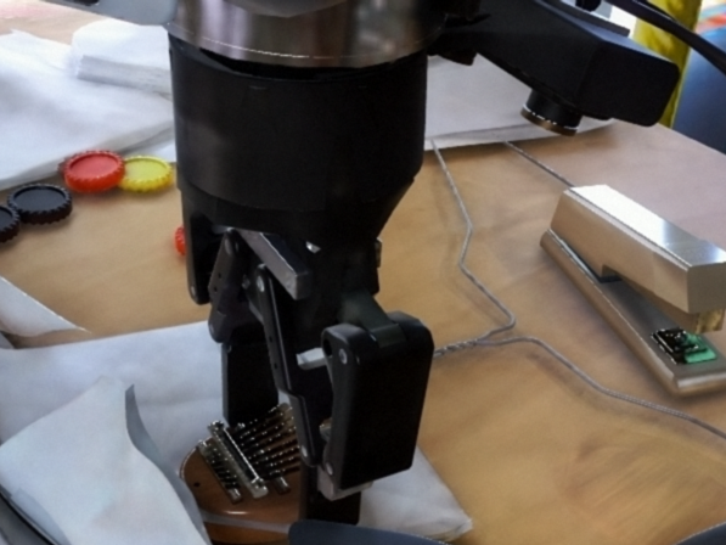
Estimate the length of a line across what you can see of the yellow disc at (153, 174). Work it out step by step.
Physical size ≈ 2.5 cm
Opposite edges: (125, 174), (172, 174)
Size in pixels = 172 − 125 = 47 px
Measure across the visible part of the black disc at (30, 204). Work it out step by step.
Physical size ≈ 3.2 cm
Opposite edges: (7, 204), (72, 204)
Size in pixels = 72 − 7 = 65 px
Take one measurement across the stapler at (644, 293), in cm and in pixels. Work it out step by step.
Physical size ≈ 6.6 cm
Opposite edges: (608, 325), (706, 240)
Size in pixels = √((706 − 608)² + (325 − 240)²) = 130 px
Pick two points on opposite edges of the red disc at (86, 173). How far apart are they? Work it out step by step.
Physical size ≈ 3.2 cm
Opposite edges: (64, 177), (125, 167)
Size in pixels = √((125 − 64)² + (177 − 167)²) = 62 px
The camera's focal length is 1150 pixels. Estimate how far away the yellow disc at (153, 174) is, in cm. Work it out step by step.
Depth = focal length × physical size ÷ size in pixels = 1150 × 2.5 ÷ 47 = 61.2 cm
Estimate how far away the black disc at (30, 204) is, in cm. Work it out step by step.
Depth = focal length × physical size ÷ size in pixels = 1150 × 3.2 ÷ 65 = 56.6 cm
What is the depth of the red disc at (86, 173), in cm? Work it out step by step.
Depth = focal length × physical size ÷ size in pixels = 1150 × 3.2 ÷ 62 = 59.4 cm
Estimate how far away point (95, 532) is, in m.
0.405
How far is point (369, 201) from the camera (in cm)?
34.1
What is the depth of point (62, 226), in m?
0.593
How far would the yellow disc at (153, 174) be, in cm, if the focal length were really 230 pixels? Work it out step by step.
Depth = focal length × physical size ÷ size in pixels = 230 × 2.5 ÷ 47 = 12.2 cm
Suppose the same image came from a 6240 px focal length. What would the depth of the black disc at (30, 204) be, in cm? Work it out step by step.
Depth = focal length × physical size ÷ size in pixels = 6240 × 3.2 ÷ 65 = 307.2 cm
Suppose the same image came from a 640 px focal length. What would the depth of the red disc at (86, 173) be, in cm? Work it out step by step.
Depth = focal length × physical size ÷ size in pixels = 640 × 3.2 ÷ 62 = 33.0 cm
